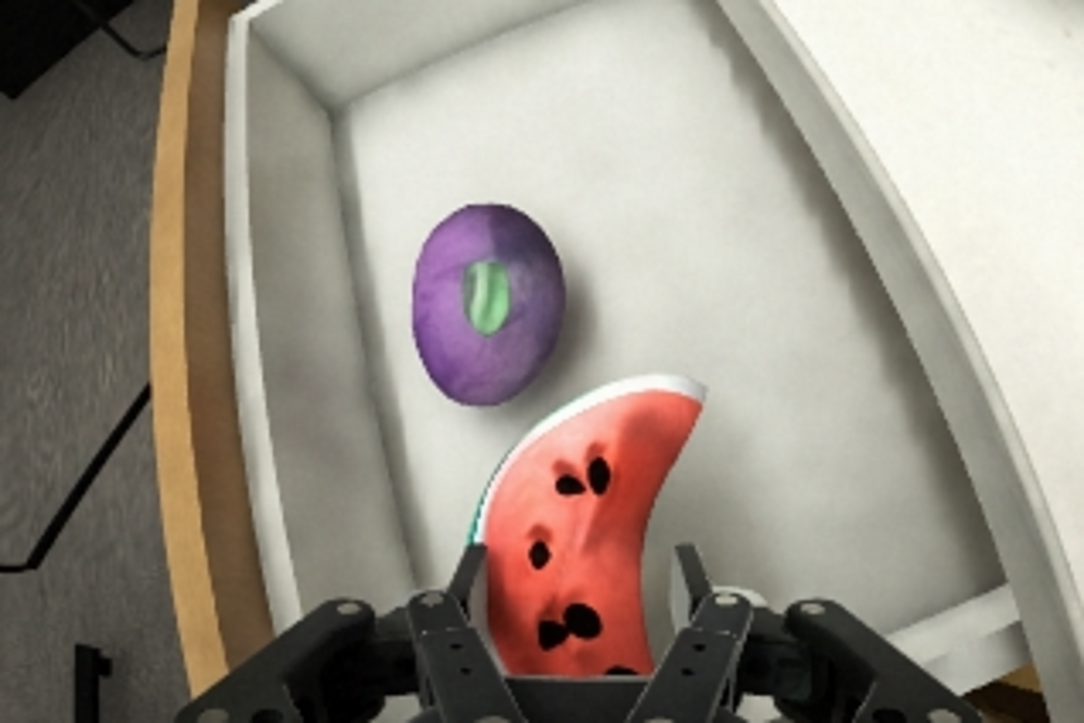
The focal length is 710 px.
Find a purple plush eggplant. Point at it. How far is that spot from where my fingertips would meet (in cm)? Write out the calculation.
Where the fingertips would meet: pixel (582, 572), depth ≈ 20.1 cm
Purple plush eggplant: pixel (506, 301), depth ≈ 25.8 cm
Ahead = object depth - fingertip depth = 25.8 - 20.1 = 5.7 cm
Right of the fingertips ≈ -2.9 cm
Down from the fingertips ≈ -8.8 cm
Distance = √(ahead² + right² + down²) = √(5.7² + (-2.9)² + (-8.8)²) = 10.9 cm
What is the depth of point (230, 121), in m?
0.28
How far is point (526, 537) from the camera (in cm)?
18.7
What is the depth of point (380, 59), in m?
0.37
